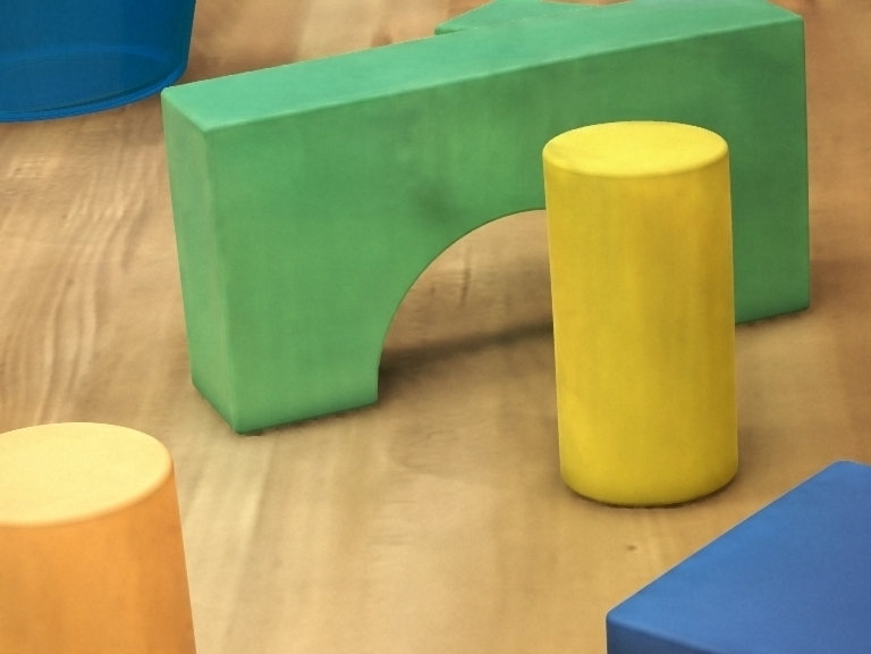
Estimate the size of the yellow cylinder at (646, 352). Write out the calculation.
Real size ≈ 8.2 cm
Opposite edges: (633, 121), (655, 505)
Apparent size = sqrt((655 - 633)^2 + (505 - 121)^2) = 385 px
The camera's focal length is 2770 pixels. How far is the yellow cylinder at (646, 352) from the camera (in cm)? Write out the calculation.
Depth = focal length * real size / apparent size = 2770 * 8.2 / 385 = 59.0 cm
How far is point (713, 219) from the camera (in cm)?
57.2
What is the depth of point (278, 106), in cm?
63.0
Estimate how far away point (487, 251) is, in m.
0.755
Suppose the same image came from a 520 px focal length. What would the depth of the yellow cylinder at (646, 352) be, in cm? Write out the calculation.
Depth = focal length * real size / apparent size = 520 * 8.2 / 385 = 11.1 cm
